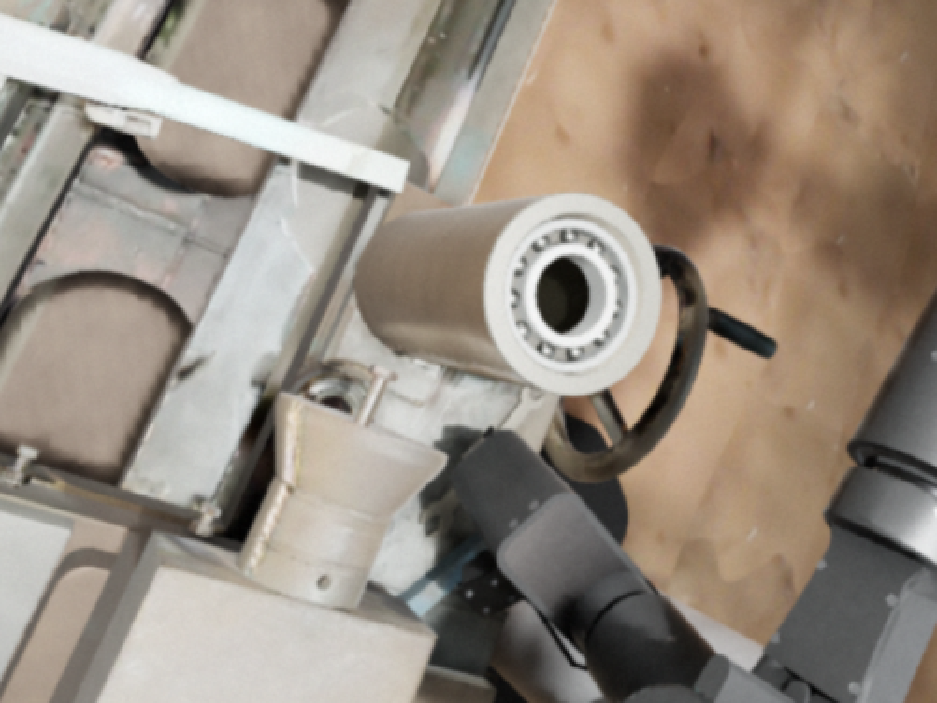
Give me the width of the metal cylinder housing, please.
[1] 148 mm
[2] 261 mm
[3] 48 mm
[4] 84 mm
[4]
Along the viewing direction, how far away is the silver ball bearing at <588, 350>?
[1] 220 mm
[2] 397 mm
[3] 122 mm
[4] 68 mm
[2]
